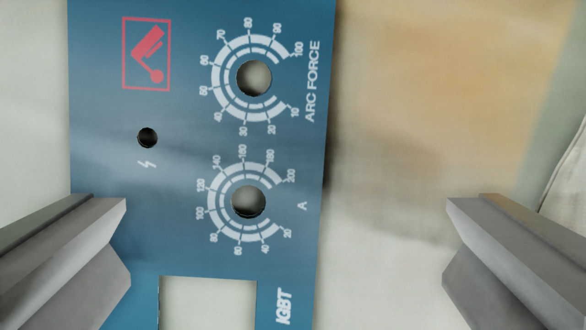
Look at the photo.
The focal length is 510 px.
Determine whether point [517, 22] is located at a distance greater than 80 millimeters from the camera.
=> yes
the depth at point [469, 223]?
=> 100 millimeters
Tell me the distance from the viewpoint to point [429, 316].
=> 137 millimeters
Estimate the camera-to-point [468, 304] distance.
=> 101 millimeters
